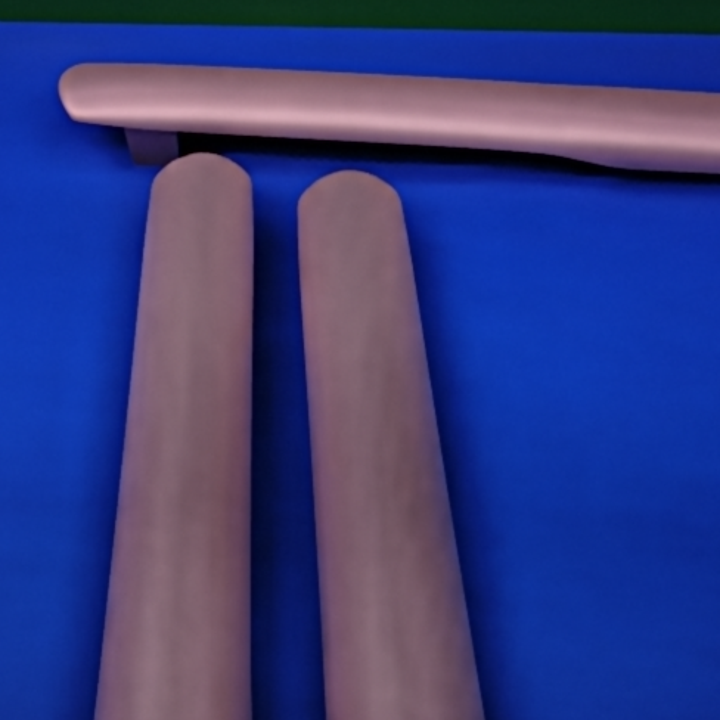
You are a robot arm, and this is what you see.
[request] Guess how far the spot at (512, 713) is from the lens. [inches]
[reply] about 7.3 inches
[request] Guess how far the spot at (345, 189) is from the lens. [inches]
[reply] about 9.6 inches
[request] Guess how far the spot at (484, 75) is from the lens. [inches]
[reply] about 12.2 inches
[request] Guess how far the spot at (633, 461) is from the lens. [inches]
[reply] about 8.8 inches
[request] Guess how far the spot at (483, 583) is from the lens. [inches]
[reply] about 8.0 inches
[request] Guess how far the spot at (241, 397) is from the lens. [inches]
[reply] about 8.2 inches
